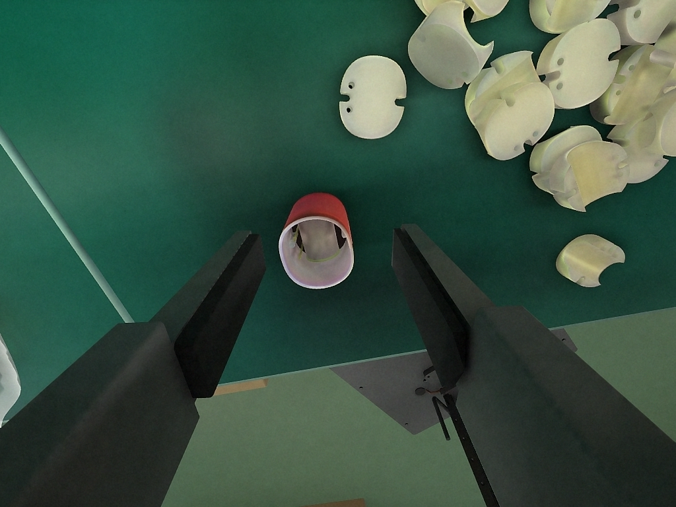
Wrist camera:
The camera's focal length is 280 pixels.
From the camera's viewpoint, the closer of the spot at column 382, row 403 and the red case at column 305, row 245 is the red case at column 305, row 245.
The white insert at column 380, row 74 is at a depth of 104 mm.
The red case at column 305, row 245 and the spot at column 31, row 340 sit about 180 mm from each other.
